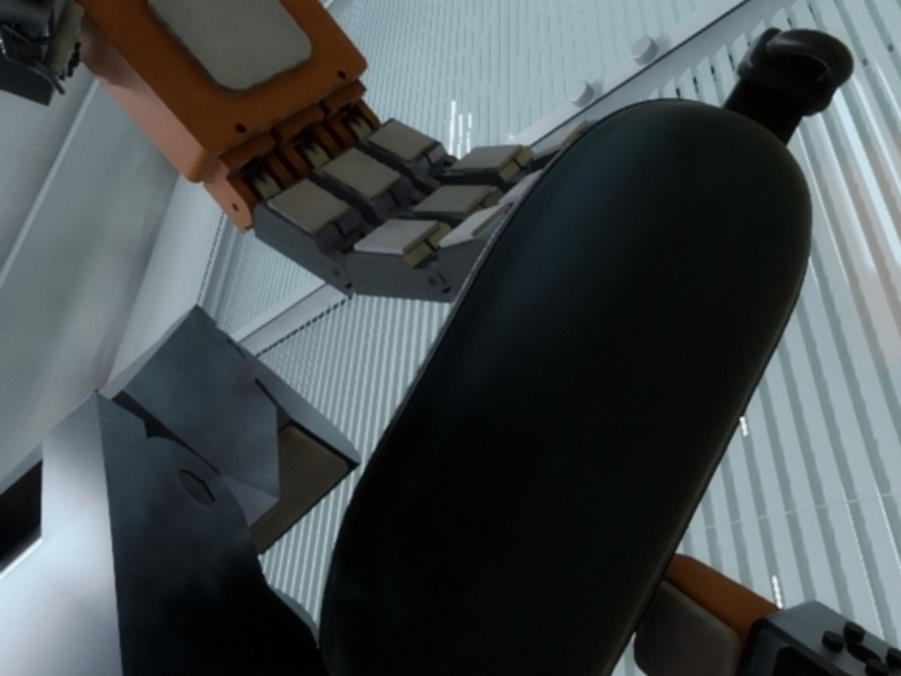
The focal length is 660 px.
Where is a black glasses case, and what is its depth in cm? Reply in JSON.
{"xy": [431, 665], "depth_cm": 12.2}
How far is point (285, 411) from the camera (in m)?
0.129
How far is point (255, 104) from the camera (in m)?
0.330
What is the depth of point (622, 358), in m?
0.124
